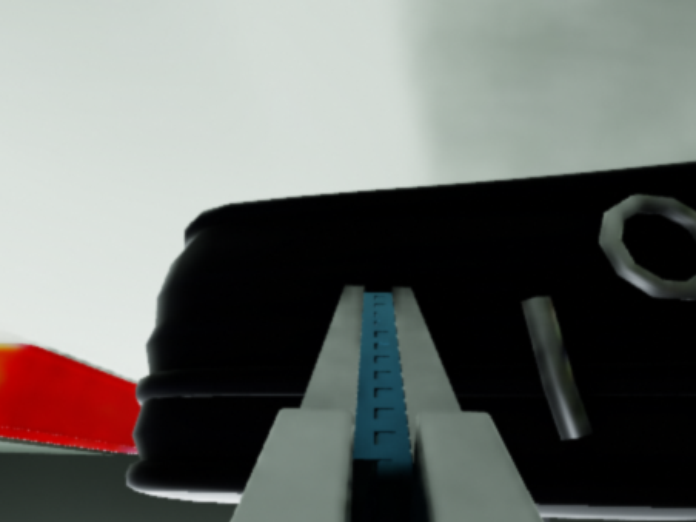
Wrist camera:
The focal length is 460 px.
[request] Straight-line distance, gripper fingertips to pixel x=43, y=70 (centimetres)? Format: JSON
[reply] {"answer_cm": 23.1}
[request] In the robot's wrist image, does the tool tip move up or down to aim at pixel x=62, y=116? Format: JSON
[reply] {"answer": "up"}
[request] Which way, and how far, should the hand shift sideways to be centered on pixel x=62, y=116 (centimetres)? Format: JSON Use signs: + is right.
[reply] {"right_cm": -16.4}
